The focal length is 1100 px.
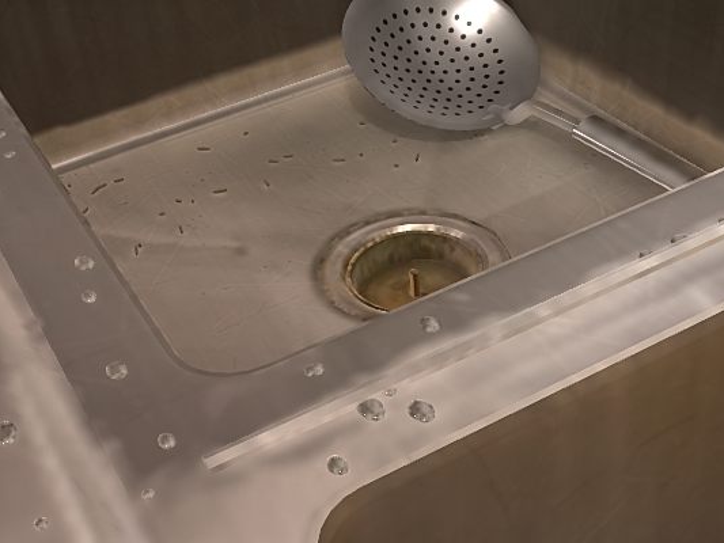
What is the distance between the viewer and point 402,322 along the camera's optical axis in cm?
29.7

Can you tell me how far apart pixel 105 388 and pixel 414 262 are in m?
0.42

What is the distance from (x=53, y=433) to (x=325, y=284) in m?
0.39

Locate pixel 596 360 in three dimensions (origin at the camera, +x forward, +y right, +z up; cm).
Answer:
(27.8, 5.9, -2.2)

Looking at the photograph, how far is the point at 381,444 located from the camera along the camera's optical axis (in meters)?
0.26

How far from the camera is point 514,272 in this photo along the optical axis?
310mm

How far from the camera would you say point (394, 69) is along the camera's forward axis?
78.5 cm

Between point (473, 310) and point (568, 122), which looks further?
point (568, 122)

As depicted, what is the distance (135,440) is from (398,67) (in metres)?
0.56

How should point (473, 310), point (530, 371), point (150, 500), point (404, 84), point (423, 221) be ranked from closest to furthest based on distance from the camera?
point (150, 500) < point (530, 371) < point (473, 310) < point (423, 221) < point (404, 84)

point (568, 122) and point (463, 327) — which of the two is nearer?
point (463, 327)

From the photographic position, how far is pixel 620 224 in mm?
323

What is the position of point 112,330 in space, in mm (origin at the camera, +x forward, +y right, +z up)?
(305, -69, -16)

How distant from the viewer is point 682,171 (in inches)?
25.77

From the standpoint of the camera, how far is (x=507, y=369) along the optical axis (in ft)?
0.91

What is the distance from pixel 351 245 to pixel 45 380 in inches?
15.66

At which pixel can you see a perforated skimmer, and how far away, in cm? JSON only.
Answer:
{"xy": [394, 52], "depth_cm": 79.3}

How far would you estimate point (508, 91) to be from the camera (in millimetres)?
780
